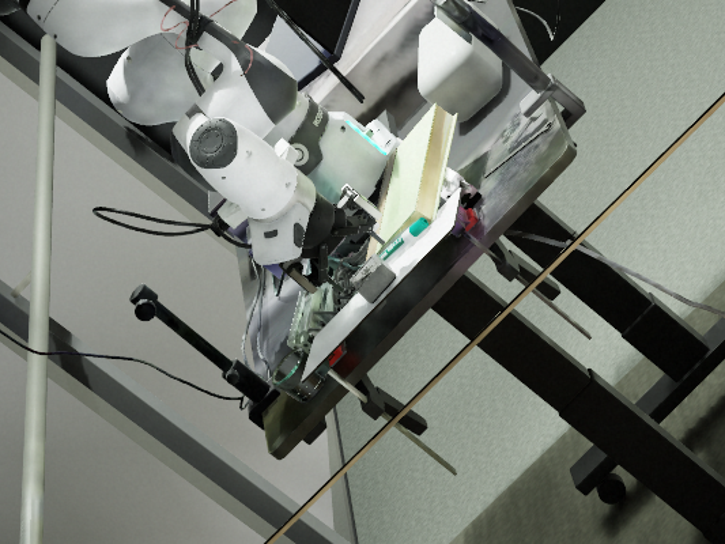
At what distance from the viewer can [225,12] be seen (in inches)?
179.08

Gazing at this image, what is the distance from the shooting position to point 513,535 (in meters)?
5.85

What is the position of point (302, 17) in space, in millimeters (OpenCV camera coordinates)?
(-90, -384, 4936)

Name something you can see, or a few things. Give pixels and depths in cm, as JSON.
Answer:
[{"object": "green book", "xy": [427, 157], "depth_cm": 450.1}, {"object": "white board", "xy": [354, 318], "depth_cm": 438.6}, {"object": "dark grey duster", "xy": [367, 276], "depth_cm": 436.2}]

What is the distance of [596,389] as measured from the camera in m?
4.70

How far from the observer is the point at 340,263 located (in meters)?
4.66

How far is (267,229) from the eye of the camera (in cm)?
421.2

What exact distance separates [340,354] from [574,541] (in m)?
1.24

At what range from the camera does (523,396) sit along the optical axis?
6191mm

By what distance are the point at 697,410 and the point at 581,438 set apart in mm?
343

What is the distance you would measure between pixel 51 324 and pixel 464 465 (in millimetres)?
846

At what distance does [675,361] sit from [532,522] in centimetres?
50.0

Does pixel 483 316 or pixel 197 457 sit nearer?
pixel 483 316

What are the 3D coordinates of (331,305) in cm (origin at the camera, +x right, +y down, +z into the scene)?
(-4.4, 4.7, 462.7)

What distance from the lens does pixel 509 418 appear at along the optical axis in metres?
6.18

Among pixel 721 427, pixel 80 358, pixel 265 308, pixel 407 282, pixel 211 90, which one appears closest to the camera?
pixel 211 90

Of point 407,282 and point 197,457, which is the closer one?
point 407,282

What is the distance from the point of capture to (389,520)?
6.32 m
